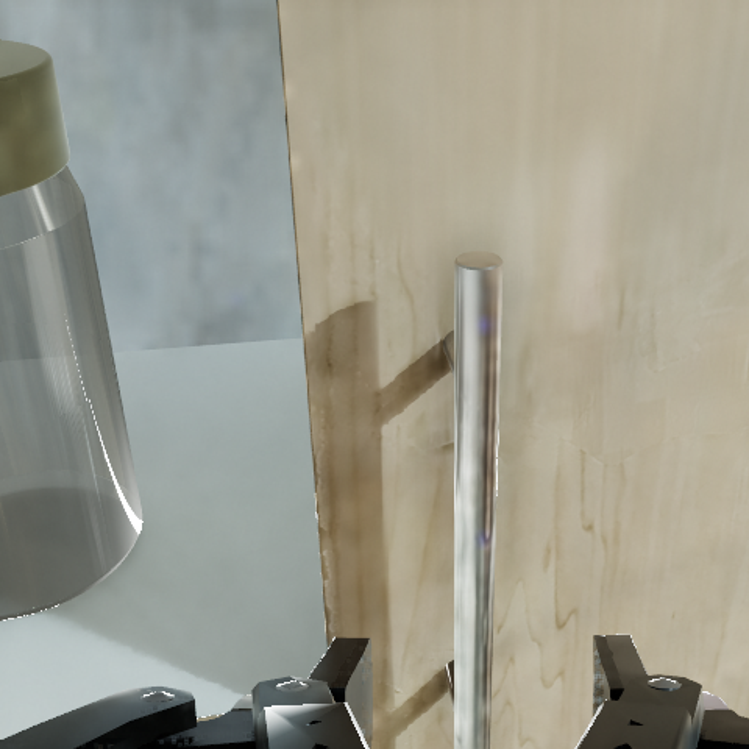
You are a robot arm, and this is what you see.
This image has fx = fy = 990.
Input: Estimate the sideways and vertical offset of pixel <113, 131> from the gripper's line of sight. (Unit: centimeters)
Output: Just 20.8cm left and 20.1cm up.
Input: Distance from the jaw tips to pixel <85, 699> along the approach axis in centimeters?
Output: 16.5cm in the pointing direction.
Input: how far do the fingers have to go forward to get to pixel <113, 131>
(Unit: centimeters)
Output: 34.0cm.
